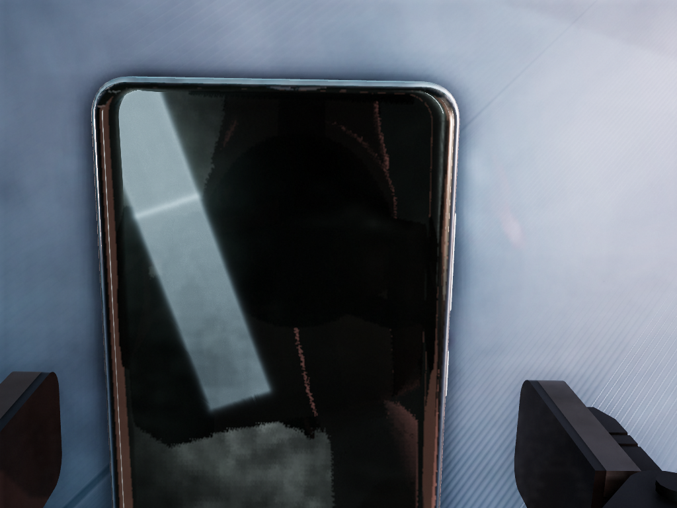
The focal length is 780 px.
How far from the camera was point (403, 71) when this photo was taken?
0.165m

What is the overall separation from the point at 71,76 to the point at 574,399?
117 mm

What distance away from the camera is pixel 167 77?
159 mm

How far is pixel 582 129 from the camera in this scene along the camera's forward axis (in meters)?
0.170

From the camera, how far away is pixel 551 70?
16.7 cm

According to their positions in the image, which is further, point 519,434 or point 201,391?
point 201,391

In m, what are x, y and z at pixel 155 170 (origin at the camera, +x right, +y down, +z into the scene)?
(-0.037, -0.017, 0.159)

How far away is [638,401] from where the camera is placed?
0.185m

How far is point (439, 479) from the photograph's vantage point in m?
0.180

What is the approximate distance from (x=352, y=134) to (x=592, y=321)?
72 mm

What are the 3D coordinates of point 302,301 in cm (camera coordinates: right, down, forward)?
(-0.8, 1.0, 16.6)

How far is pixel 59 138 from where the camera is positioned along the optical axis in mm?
165

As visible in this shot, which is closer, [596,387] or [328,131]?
[328,131]

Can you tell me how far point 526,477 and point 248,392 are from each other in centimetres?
6.2

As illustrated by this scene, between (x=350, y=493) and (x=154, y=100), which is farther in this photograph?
(x=350, y=493)

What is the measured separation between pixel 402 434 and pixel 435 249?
4.3 cm

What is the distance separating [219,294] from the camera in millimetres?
165

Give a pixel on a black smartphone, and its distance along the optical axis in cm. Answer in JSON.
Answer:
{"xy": [341, 186], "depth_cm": 16.1}
